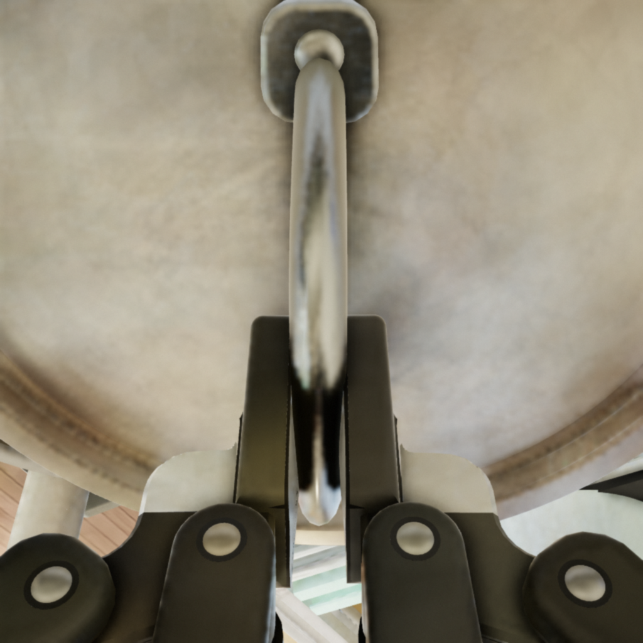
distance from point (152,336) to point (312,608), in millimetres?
480 millimetres.
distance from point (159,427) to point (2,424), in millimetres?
38 millimetres.
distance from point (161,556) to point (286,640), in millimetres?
661 millimetres.
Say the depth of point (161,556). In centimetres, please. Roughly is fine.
9 centimetres.
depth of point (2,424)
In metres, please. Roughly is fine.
0.18 metres.
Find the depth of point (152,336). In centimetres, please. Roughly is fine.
16 centimetres.
